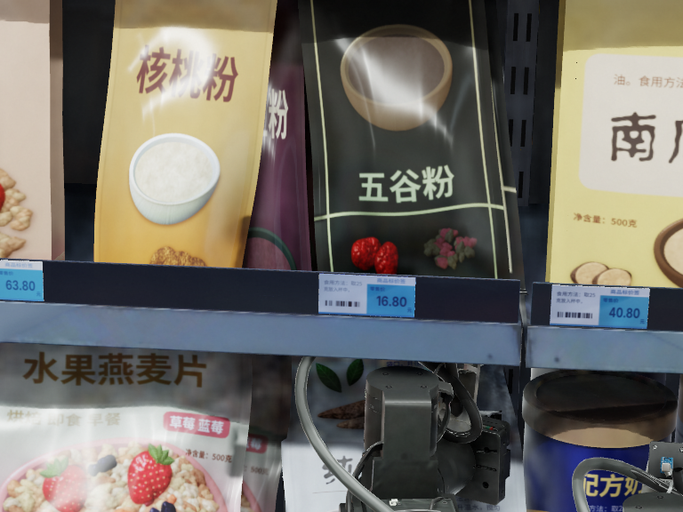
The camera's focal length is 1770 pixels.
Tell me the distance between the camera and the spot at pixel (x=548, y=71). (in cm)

About 166 centimeters

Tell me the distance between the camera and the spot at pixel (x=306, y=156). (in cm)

About 146 centimeters

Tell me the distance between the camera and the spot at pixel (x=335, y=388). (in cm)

About 159 centimeters

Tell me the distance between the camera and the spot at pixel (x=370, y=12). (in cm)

About 138 centimeters

